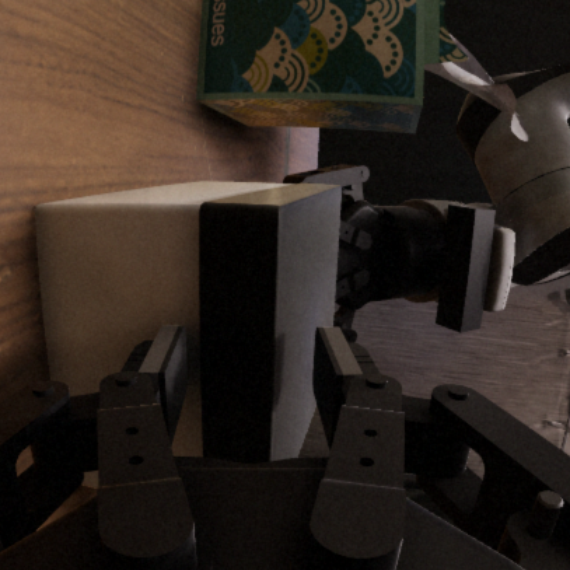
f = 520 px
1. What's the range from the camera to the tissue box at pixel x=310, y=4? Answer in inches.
About 10.2 inches.
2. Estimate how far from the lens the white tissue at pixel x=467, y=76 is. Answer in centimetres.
About 26.7 centimetres.
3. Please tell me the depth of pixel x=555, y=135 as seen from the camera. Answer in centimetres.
About 37.6 centimetres.
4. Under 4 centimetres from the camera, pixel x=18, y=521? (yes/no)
No.
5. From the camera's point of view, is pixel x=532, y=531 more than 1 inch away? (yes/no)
Yes.
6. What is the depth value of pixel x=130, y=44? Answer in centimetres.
About 20.7 centimetres.
